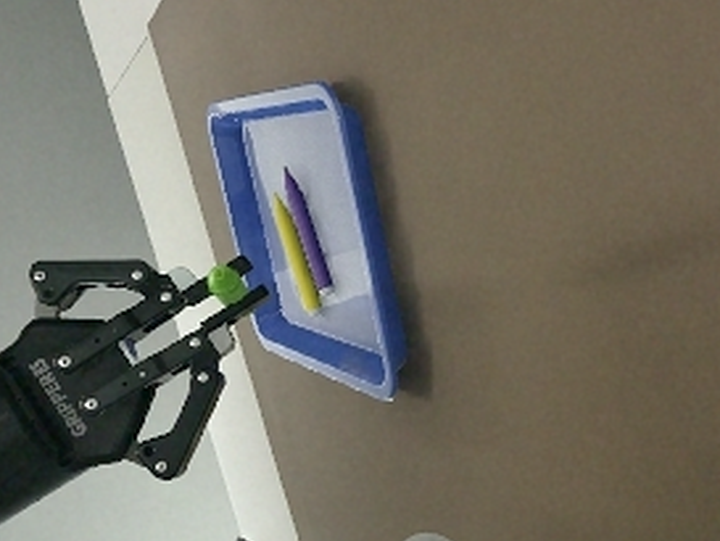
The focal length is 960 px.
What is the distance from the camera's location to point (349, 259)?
85.2 centimetres

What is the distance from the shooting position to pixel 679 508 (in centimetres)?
53.2

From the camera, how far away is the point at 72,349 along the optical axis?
1.627 ft

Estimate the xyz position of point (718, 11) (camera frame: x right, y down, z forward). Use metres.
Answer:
(0.161, -0.116, 0.413)

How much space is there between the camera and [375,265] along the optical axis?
30.33 inches

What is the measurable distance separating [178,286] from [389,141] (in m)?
0.270

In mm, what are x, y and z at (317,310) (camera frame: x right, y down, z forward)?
(-37, 38, 930)

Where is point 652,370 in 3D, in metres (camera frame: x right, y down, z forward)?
(0.164, 0.056, 0.521)

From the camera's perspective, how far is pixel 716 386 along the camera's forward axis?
1.571ft

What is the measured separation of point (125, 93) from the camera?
1.452 m

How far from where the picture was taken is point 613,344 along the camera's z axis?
54.7 centimetres

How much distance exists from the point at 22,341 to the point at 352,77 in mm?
355

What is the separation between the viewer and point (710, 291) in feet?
1.523

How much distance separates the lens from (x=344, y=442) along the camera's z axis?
99.4 cm
